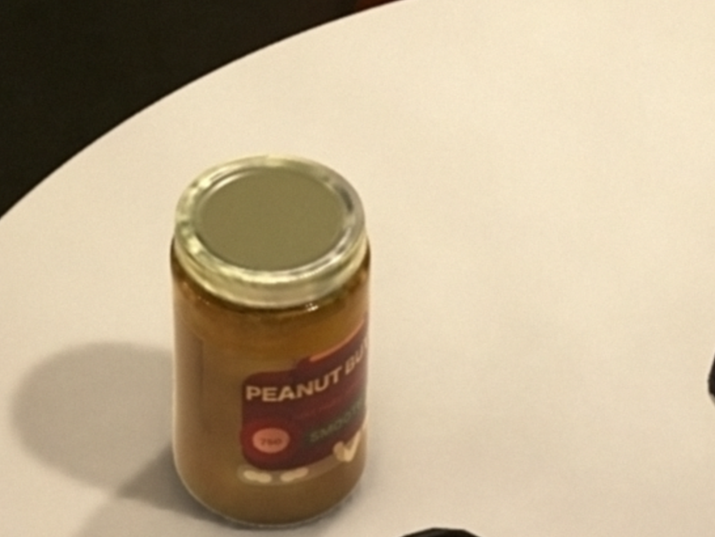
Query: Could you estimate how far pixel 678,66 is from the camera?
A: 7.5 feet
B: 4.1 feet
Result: A
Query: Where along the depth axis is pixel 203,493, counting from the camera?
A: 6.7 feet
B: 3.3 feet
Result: A
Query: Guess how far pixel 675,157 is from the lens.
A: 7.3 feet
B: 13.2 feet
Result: A
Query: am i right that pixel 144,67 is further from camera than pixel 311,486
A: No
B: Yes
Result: B
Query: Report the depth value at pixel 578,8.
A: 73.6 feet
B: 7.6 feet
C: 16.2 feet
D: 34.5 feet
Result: B
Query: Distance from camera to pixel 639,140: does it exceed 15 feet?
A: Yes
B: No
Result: B
